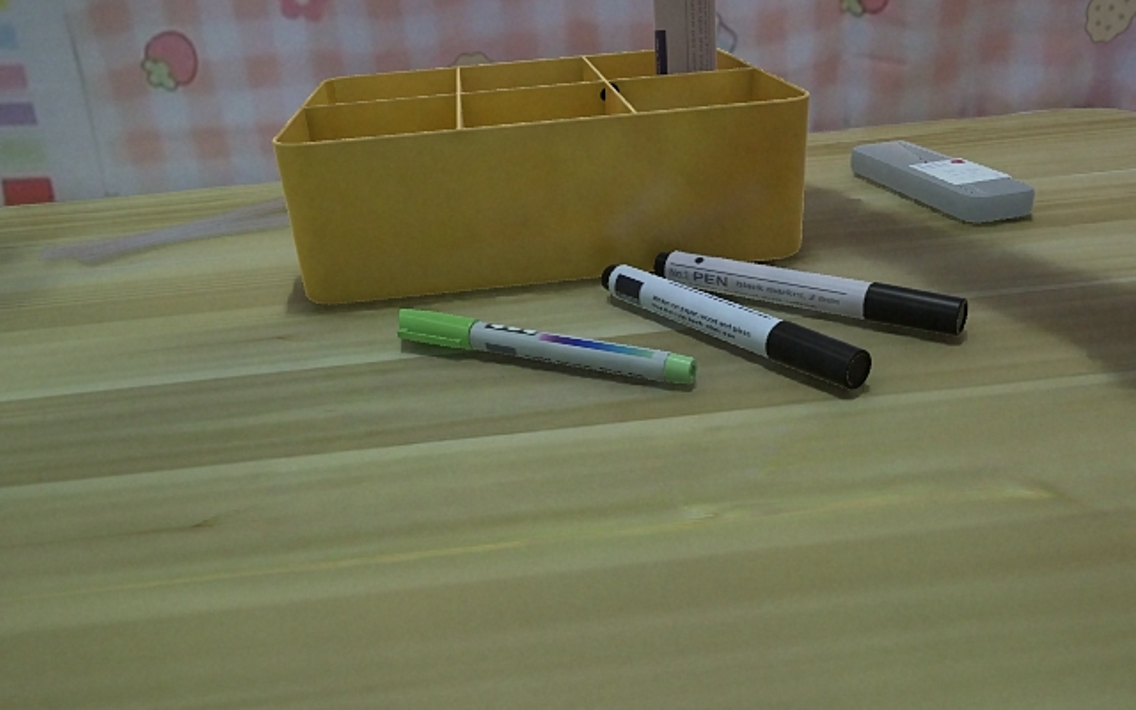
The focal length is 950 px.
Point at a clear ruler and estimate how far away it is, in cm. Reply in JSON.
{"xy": [249, 224], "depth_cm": 61.1}
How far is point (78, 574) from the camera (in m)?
0.28
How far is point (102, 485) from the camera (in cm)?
33.1
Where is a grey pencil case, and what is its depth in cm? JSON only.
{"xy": [925, 181], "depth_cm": 54.9}
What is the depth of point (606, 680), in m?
0.23
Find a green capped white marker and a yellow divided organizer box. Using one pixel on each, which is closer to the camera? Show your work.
Green capped white marker: pixel (629, 361), depth ≈ 37.2 cm
Yellow divided organizer box: pixel (666, 142), depth ≈ 45.5 cm
Compare the depths: 37.2 < 45.5
Closer to the camera: green capped white marker
